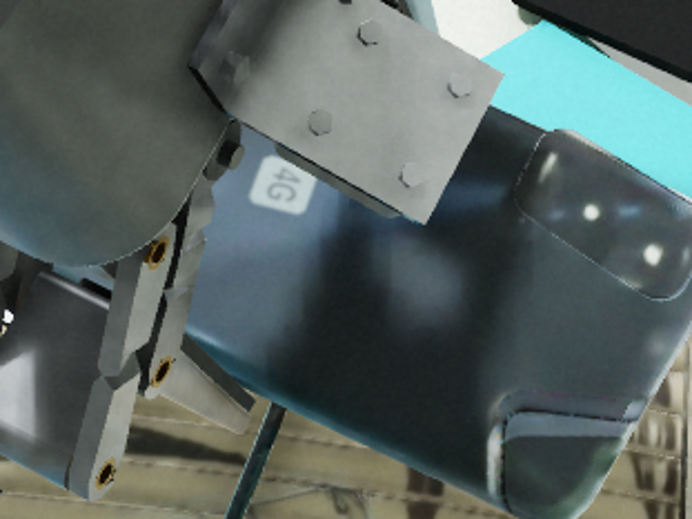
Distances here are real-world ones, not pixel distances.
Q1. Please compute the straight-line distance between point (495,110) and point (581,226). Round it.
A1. The direct distance between point (495,110) and point (581,226) works out to 3 cm.

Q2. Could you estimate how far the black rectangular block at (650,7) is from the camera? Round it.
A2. From where the picture was taken, the black rectangular block at (650,7) is about 51 cm away.

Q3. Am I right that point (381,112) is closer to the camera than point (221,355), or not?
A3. Yes

